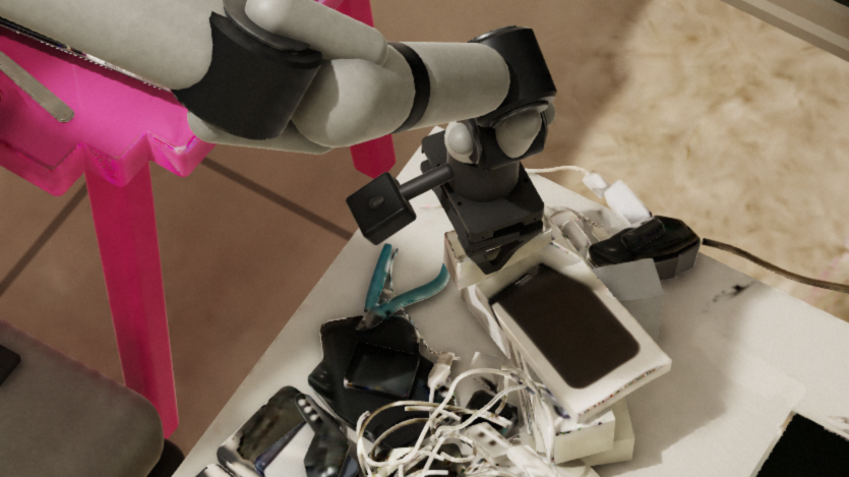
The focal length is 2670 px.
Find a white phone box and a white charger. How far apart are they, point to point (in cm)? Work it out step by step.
White phone box: pixel (581, 337), depth ≈ 212.6 cm
White charger: pixel (620, 201), depth ≈ 228.2 cm
Difference in the image plane ≈ 11.3 cm
Depth difference = 228.2 - 212.6 = 15.6 cm
Total distance = √(difference in the image plane² + depth difference²) = √(11.3² + 15.6²) = 19.3 cm
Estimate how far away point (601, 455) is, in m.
2.16
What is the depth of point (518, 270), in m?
2.16
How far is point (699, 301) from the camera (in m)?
2.27
